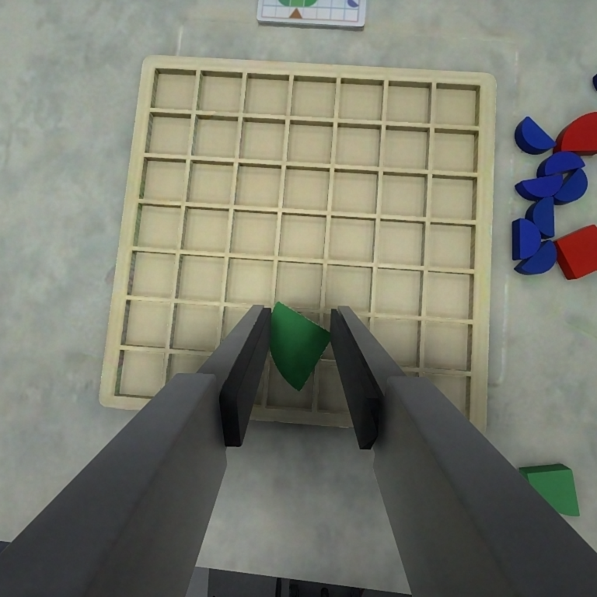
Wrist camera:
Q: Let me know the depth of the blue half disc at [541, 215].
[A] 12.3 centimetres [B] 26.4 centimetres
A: [A]
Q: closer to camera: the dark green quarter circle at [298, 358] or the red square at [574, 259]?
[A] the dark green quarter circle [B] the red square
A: [A]
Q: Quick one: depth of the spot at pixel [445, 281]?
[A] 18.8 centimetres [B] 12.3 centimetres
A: [B]
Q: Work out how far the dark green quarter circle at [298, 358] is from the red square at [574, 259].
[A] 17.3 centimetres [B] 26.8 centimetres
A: [A]
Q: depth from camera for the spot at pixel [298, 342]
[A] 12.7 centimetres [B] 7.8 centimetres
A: [B]
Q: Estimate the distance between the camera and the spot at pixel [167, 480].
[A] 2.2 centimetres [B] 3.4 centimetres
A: [A]
